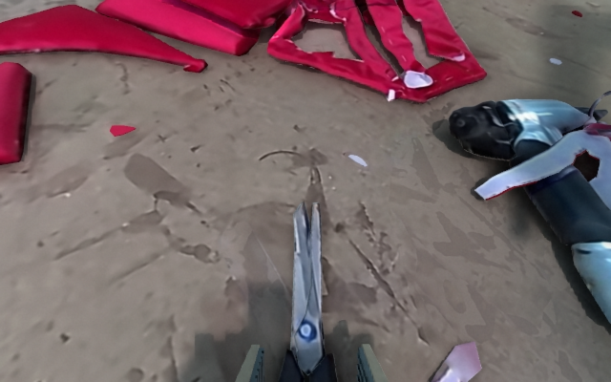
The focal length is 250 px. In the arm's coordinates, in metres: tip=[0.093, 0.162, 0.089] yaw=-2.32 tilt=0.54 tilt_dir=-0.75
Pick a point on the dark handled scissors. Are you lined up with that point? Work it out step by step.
Dark handled scissors: at (309, 359)
Spot straight below the gripper: (309, 356)
Offset right in the picture ~ 0.000 m
Offset up in the picture ~ -0.001 m
Picture right, in the arm's axes = (cos(yaw), sin(yaw)) = (cos(-2.32), sin(-2.32)) = (-0.681, -0.732)
Picture up, in the arm's axes = (-sin(yaw), cos(yaw)) = (0.732, -0.681)
Move = offset right * picture right + offset up * picture up = 0.000 * (-0.681, -0.732) + (-0.001) * (0.732, -0.681) = (-0.001, 0.001) m
New position = tip + move = (0.093, 0.162) + (-0.001, 0.001) = (0.092, 0.163) m
Length of the move = sqrt((-0.001)**2 + 0.001**2) = 0.001 m
Lined up (within 0.02 m)? 0.001 < 0.02, so yes
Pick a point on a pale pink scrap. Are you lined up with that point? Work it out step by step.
Pale pink scrap: at (467, 361)
Spot straight below the gripper: (309, 356)
Offset right in the picture ~ 0.100 m
Offset up in the picture ~ -0.002 m
Picture right, in the arm's axes = (cos(yaw), sin(yaw)) = (cos(-2.32), sin(-2.32)) = (-0.681, -0.732)
Picture up, in the arm's axes = (-sin(yaw), cos(yaw)) = (0.732, -0.681)
Move = offset right * picture right + offset up * picture up = 0.100 * (-0.681, -0.732) + (-0.002) * (0.732, -0.681) = (-0.070, -0.072) m
New position = tip + move = (0.093, 0.162) + (-0.070, -0.072) = (0.023, 0.090) m
Length of the move = sqrt((-0.070)**2 + (-0.072)**2) = 0.100 m
Lined up (within 0.02 m)? 0.100 >= 0.02, so no
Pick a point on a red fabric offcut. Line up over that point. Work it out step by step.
Red fabric offcut: at (447, 39)
Spot straight below the gripper: (309, 356)
Offset right in the picture ~ 0.188 m
Offset up in the picture ~ 0.354 m
Picture right, in the arm's axes = (cos(yaw), sin(yaw)) = (cos(-2.32), sin(-2.32)) = (-0.681, -0.732)
Picture up, in the arm's axes = (-sin(yaw), cos(yaw)) = (0.732, -0.681)
Move = offset right * picture right + offset up * picture up = 0.188 * (-0.681, -0.732) + 0.354 * (0.732, -0.681) = (0.131, -0.379) m
New position = tip + move = (0.093, 0.162) + (0.131, -0.379) = (0.224, -0.217) m
Length of the move = sqrt(0.131**2 + (-0.379)**2) = 0.401 m
Already lined up (within 0.02 m)? 0.401 >= 0.02, so no
